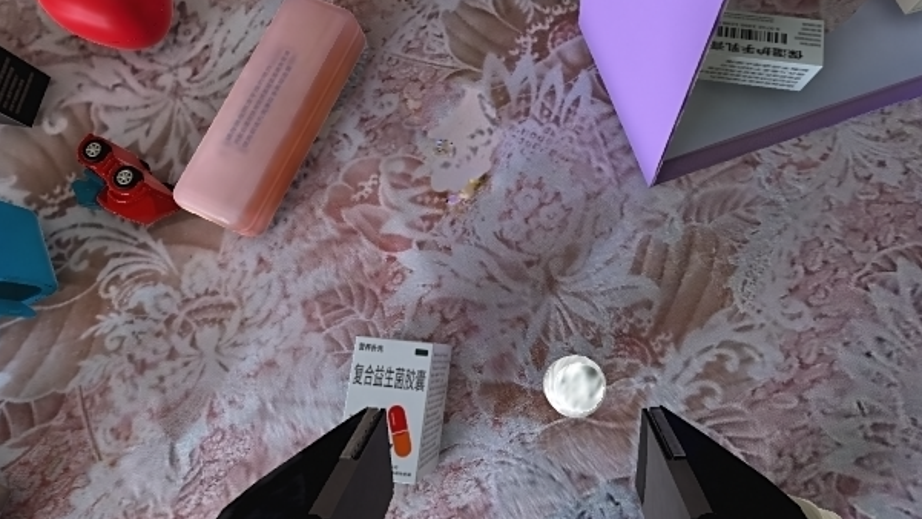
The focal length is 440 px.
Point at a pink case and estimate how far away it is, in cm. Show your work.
Pixel: (319, 57)
Opposite edges: (213, 221), (332, 3)
Apparent span = sqrt((332 - 213)^2 + (221 - 3)^2) = 248 px
Real span: about 14.8 cm
Distance from the camera = focal length * real span / apparent span = 440 * 14.8 / 248 = 26.3 cm
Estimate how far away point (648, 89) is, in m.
0.235
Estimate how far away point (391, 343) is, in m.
0.223
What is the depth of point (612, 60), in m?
0.268
